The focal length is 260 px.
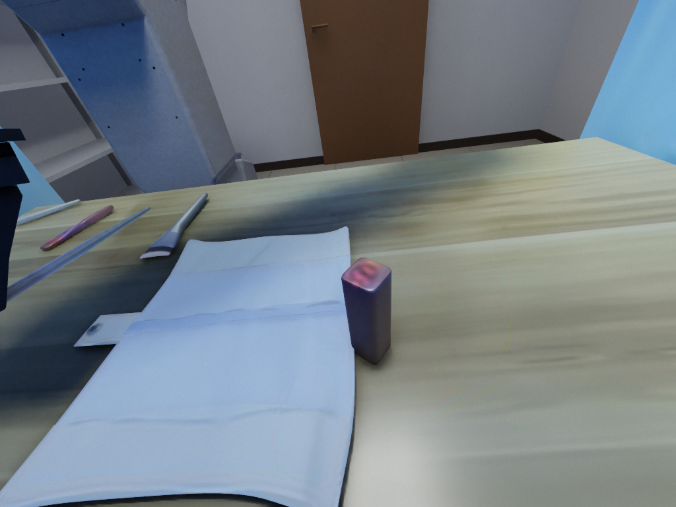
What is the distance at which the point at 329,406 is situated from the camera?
0.499ft

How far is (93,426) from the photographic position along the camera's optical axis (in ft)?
0.530

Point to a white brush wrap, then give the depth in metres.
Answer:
(248, 402), 0.163 metres

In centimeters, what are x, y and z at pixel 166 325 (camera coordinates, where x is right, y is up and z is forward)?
(-14.5, -6.0, 22.3)

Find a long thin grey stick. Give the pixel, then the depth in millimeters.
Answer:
(47, 267), 192 millimeters

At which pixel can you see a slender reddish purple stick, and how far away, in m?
[89, 220], 0.399 m

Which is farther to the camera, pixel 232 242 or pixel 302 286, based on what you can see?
pixel 232 242

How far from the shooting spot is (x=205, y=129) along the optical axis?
542 mm

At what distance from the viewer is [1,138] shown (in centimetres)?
13.4

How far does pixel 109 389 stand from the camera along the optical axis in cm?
18.2

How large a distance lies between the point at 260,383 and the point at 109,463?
0.280ft

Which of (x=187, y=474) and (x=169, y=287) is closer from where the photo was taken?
(x=187, y=474)

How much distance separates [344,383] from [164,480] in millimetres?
104

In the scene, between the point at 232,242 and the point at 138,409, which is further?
the point at 232,242

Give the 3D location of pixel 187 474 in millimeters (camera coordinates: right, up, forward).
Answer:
(-78, -114, 136)

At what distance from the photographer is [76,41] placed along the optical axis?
421mm

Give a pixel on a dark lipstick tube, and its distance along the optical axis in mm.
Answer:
(371,352), 168 mm

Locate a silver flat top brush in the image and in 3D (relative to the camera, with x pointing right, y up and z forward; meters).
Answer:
(167, 239), at (-0.210, 0.017, 0.324)

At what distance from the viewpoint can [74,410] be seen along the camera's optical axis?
17.2cm

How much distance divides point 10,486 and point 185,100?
538mm

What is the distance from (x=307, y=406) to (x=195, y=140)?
0.545 metres

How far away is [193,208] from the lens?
0.379 m
